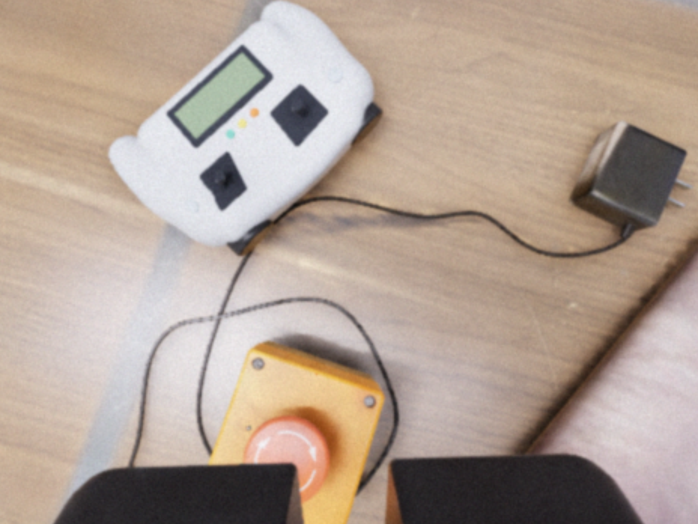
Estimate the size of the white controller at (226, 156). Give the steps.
Physical span ~ 14.3 cm
Opposite edges: (160, 216), (347, 50)
Span in the image = sqrt((347 - 160)**2 + (216 - 50)**2) = 250 px
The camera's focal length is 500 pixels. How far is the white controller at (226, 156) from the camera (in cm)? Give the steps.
Distance from the camera = focal length * physical span / span in the image = 500 * 14.3 / 250 = 28.6 cm
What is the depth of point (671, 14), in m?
0.335
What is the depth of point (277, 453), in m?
0.212
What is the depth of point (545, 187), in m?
0.318
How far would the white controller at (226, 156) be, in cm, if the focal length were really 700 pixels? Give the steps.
Distance from the camera = focal length * physical span / span in the image = 700 * 14.3 / 250 = 40.0 cm
